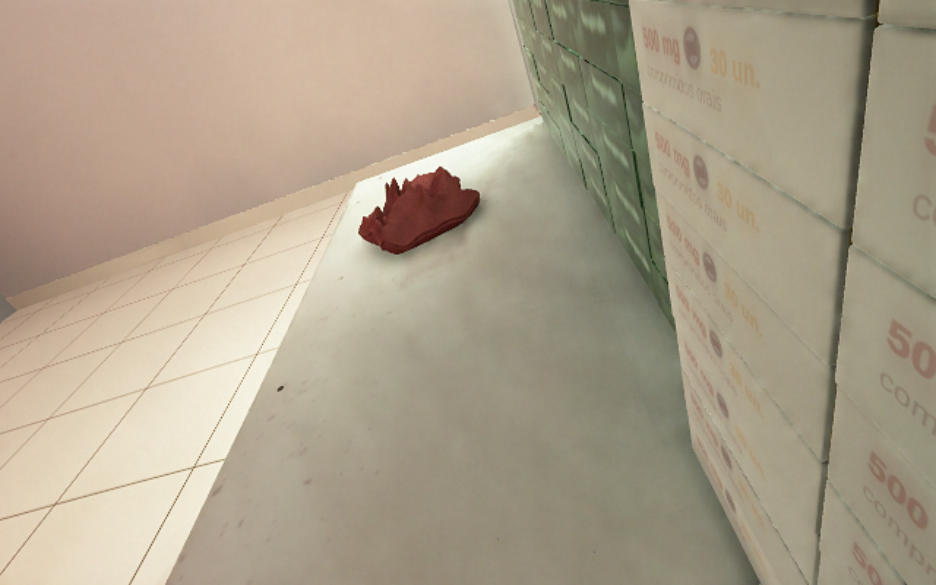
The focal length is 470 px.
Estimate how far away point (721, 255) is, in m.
0.09
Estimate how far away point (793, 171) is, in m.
0.06
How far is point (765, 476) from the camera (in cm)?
10.6
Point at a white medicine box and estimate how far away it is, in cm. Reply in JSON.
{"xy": [780, 367], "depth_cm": 8.1}
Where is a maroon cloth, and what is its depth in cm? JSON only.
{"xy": [402, 209], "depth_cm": 43.0}
